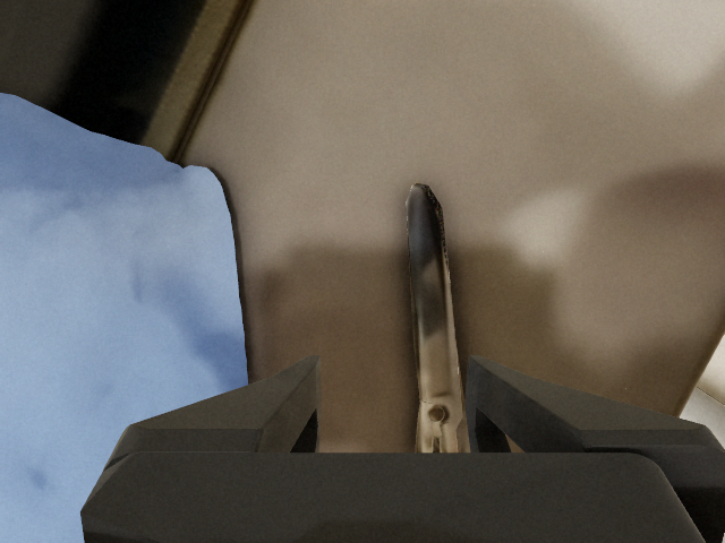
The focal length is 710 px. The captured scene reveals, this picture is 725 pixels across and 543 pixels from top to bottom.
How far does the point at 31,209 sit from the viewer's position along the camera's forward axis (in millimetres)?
257

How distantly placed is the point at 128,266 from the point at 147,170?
0.035m

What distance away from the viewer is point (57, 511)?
25.1cm

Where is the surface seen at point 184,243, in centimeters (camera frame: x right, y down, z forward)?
(-6.4, -1.0, 25.7)

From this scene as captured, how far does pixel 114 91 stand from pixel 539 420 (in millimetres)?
209

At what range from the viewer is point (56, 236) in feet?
0.833

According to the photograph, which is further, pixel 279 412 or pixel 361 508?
pixel 279 412

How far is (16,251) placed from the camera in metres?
0.255

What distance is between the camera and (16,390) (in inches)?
10.05

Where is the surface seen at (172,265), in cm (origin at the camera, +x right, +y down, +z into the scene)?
(-6.8, -0.2, 25.8)

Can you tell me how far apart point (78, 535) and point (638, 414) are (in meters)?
0.215

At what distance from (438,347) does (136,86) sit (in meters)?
0.145

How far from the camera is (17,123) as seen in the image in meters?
0.257

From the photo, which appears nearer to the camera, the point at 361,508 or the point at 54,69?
the point at 361,508

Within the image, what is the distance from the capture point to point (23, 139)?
257 millimetres

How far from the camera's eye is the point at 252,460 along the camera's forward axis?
0.088 meters

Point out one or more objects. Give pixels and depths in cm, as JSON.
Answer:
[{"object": "steel scissors", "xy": [427, 224], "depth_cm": 26.2}]

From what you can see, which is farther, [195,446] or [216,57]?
[216,57]
